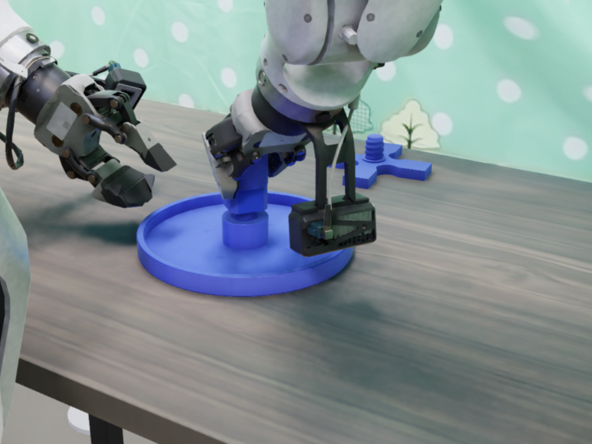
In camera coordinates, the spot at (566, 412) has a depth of 0.599 m.
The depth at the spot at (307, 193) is 0.963 m.
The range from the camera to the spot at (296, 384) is 0.625 m.
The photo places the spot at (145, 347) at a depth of 0.669 m.
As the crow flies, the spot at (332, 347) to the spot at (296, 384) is 0.057 m.
